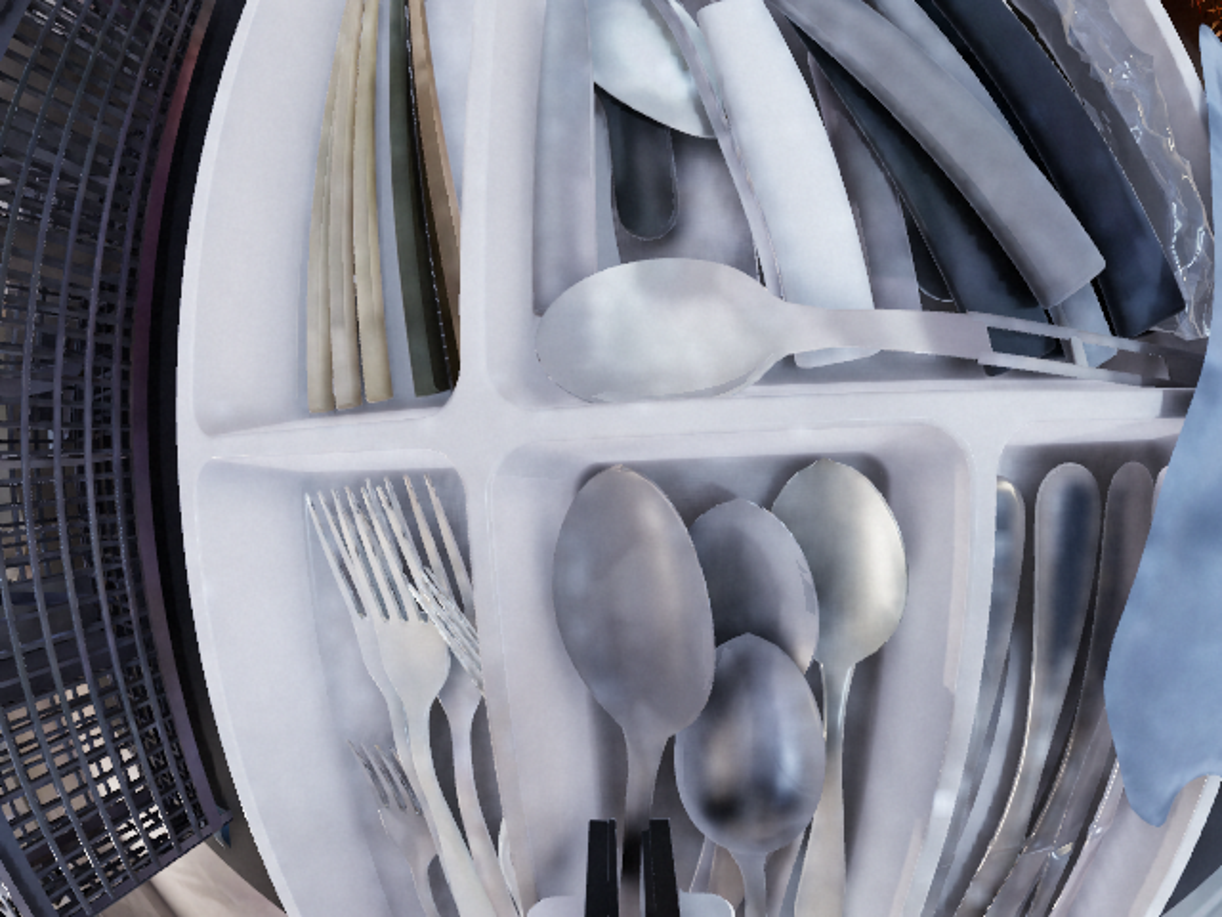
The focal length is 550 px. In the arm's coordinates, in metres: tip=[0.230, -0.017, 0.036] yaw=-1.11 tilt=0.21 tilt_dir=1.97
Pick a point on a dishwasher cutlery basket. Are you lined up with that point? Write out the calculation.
Dishwasher cutlery basket: at (79, 639)
Spot straight below the gripper: (640, 805)
Error right in the image ≈ -0.197 m
Error up in the image ≈ 0.035 m
Image right, in the arm's axes = (cos(yaw), sin(yaw)) = (cos(-1.11), sin(-1.11)) = (0.445, -0.896)
Image up, in the arm's axes = (-sin(yaw), cos(yaw)) = (0.896, 0.445)
Move = error right × image right + error up × image up = -0.197 × (0.445, -0.896) + 0.035 × (0.896, 0.445) = (-0.056, 0.192) m
New position = tip + move = (0.230, -0.017) + (-0.056, 0.192) = (0.174, 0.175) m
Distance to move = √((-0.056)² + 0.192²) = 0.200 m
Lined up (within 0.02 m)? 0.200 ≥ 0.02, so no
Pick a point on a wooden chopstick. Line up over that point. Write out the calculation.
Wooden chopstick: at (430, 102)
Spot straight below the gripper: (640, 805)
Error right in the image ≈ -0.063 m
Error up in the image ≈ 0.210 m
Image right, in the arm's axes = (cos(yaw), sin(yaw)) = (cos(-1.11), sin(-1.11)) = (0.445, -0.896)
Image up, in the arm's axes = (-sin(yaw), cos(yaw)) = (0.896, 0.445)
Move = error right × image right + error up × image up = -0.063 × (0.445, -0.896) + 0.210 × (0.896, 0.445) = (0.160, 0.150) m
New position = tip + move = (0.230, -0.017) + (0.160, 0.150) = (0.390, 0.133) m
Distance to move = √(0.160² + 0.150²) = 0.219 m
Lined up already (within 0.02 m)? 0.219 ≥ 0.02, so no
